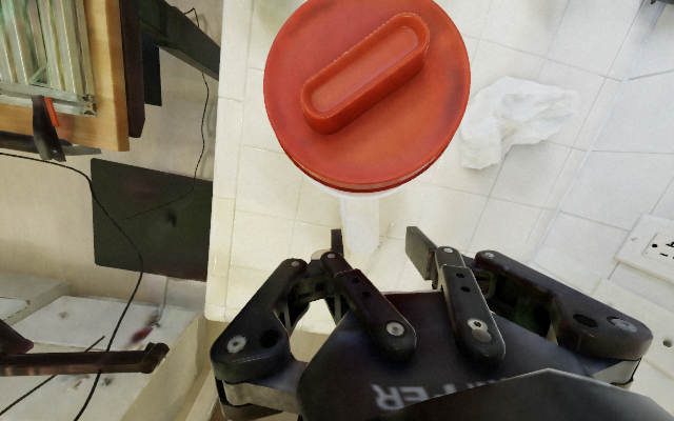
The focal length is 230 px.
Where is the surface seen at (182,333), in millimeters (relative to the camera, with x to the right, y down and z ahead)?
(-857, 682, 1267)

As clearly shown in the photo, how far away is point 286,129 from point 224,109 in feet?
0.91

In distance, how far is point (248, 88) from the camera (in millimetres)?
343

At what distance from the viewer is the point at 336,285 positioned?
0.10 m

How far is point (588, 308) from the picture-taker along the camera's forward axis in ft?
0.26

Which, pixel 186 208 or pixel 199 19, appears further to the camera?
pixel 186 208

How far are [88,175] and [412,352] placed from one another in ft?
6.00

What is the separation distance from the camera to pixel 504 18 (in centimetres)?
33.3

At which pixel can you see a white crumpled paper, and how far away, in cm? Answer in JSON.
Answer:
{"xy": [519, 122], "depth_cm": 33.5}

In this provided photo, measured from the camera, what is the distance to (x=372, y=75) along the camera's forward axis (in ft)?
0.39

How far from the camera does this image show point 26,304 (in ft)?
3.88

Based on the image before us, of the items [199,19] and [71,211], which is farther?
[71,211]

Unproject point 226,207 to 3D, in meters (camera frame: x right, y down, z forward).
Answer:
(-0.190, -0.005, 0.393)

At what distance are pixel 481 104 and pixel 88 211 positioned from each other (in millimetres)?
1902

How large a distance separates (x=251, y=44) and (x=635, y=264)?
618 mm

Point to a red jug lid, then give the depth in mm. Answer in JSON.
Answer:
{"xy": [380, 101], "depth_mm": 132}

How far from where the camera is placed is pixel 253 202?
39.4 centimetres

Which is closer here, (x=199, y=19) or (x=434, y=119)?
(x=434, y=119)

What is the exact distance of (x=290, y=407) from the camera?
0.07 metres
